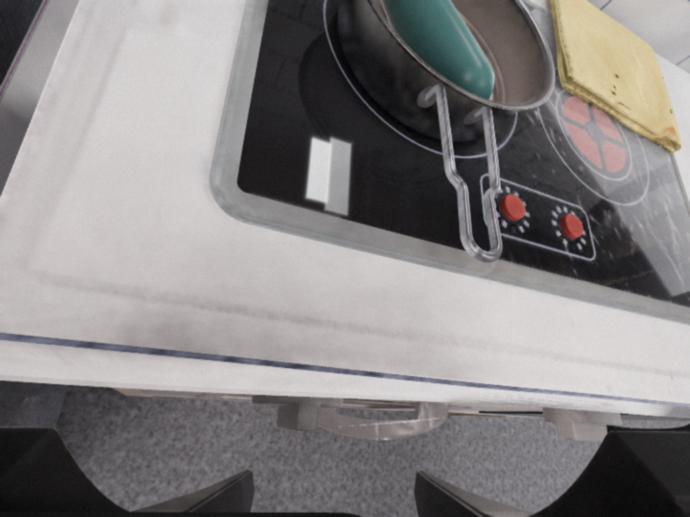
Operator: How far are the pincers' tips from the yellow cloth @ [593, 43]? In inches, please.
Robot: 11.4 in.
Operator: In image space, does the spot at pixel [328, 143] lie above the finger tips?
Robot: Yes.
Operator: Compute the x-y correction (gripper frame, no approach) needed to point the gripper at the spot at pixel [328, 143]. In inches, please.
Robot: 0.1 in left and 4.6 in up.
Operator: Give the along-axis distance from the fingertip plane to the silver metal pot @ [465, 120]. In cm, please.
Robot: 5.4 cm.
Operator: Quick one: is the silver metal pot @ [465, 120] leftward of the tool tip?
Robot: No.
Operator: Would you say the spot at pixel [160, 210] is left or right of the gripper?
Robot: Left.
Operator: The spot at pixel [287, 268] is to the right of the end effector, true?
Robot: No.
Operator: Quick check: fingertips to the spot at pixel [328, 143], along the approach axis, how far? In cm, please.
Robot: 4.3 cm.
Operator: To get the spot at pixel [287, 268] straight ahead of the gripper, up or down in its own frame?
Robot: Up.
